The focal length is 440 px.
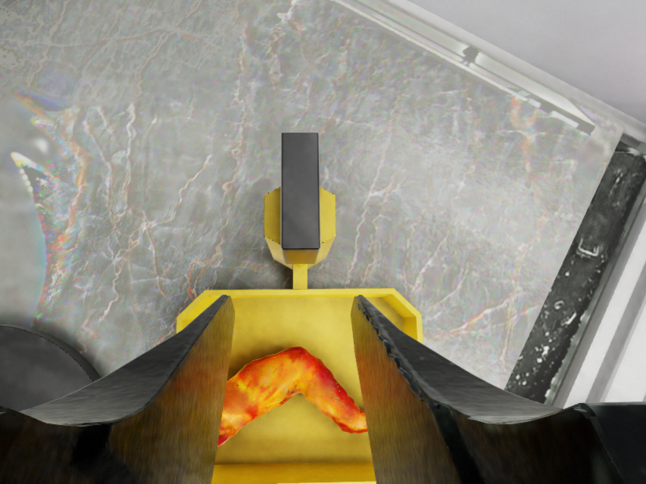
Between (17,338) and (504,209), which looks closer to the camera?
(17,338)

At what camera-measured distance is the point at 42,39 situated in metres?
0.287

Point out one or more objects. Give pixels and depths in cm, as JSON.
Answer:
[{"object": "red orange chicken wing", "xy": [245, 399], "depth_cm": 23.0}]

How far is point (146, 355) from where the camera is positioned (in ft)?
0.299

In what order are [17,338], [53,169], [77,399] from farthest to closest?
[53,169], [17,338], [77,399]

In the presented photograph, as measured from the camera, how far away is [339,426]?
24.1cm

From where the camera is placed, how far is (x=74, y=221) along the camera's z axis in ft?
0.877

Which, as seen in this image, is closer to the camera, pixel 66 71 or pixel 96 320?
pixel 96 320

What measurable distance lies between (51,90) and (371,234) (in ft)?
0.739

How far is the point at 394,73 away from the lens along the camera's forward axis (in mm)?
296

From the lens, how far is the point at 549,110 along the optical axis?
297 mm

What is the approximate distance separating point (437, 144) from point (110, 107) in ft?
0.696

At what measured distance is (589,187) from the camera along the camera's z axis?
28.9 cm

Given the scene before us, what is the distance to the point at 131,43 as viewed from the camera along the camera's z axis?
29.0cm

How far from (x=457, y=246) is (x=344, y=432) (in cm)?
13.0

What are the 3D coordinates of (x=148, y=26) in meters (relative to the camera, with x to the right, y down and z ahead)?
(-0.116, -0.145, 0.293)

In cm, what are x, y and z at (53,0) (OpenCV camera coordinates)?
(-18.1, -16.2, 29.3)

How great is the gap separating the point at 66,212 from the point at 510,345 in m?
0.282
